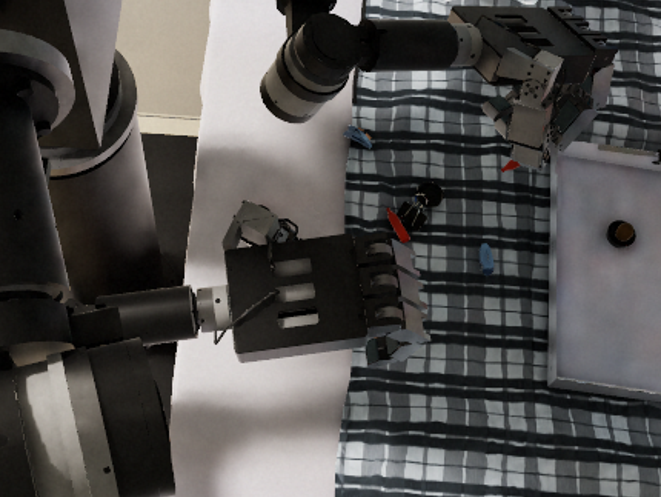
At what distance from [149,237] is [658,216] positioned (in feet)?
2.017

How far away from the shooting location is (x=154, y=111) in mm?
2137

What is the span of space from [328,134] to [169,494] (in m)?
0.758

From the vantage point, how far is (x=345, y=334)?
0.957 metres

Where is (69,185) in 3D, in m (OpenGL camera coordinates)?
(-0.263, 0.064, -1.065)

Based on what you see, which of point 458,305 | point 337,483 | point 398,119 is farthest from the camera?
point 398,119

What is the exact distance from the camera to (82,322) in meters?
0.620

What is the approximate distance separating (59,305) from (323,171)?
0.696m

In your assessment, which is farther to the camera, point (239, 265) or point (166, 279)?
point (166, 279)

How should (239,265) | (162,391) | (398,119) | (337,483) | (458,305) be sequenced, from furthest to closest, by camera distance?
(162,391) → (398,119) → (458,305) → (337,483) → (239,265)

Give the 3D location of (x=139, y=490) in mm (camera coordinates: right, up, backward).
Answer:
(-104, -132, -581)

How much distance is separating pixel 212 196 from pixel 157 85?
0.855 metres

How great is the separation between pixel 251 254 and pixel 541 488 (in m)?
0.414

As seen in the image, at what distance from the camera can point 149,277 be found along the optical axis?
4.587 ft

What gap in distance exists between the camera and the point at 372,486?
112.4cm

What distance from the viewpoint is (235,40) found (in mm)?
1344

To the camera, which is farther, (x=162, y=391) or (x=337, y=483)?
(x=162, y=391)

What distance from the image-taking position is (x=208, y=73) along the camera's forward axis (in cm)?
132.3

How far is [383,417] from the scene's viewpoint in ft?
3.774

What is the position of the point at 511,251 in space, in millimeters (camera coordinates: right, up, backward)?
(209, -3, -1246)

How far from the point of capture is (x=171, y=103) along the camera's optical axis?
6.913 feet

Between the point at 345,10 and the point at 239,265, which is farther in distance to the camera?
the point at 345,10

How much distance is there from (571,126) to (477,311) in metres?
0.229
